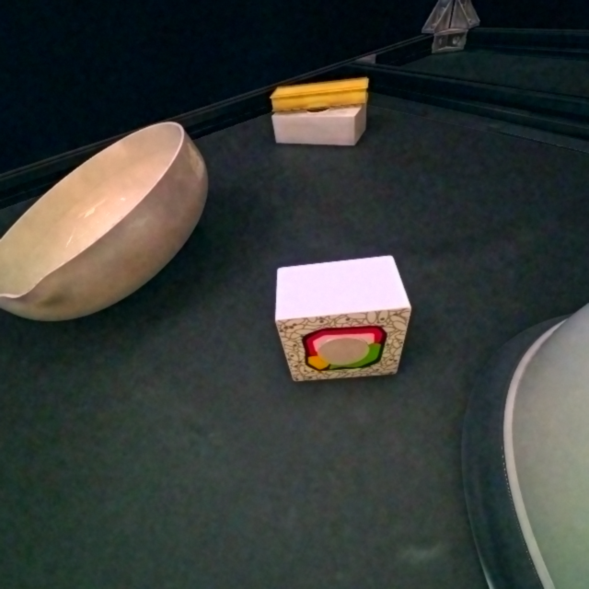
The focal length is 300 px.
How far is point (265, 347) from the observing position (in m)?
0.12

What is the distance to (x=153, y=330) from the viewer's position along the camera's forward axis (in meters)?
0.14

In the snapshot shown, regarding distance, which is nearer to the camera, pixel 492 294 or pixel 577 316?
pixel 577 316

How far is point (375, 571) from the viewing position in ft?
0.24

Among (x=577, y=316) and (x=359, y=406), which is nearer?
(x=577, y=316)

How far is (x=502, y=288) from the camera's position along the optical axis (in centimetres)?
12.4

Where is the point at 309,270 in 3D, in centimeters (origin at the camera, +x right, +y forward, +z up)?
(0.5, 9.2, 0.7)

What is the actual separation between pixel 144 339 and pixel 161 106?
0.855 feet

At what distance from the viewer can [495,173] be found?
7.17 inches

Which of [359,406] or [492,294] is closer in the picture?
[359,406]

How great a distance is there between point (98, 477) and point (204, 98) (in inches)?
13.07

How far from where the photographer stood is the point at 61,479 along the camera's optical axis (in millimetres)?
97

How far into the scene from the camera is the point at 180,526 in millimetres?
84

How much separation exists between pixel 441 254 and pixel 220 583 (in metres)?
0.14

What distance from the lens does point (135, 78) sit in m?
0.26

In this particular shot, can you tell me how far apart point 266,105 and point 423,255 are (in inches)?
10.59

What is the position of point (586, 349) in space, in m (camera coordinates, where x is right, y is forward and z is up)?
(0.061, 0.063, -0.012)
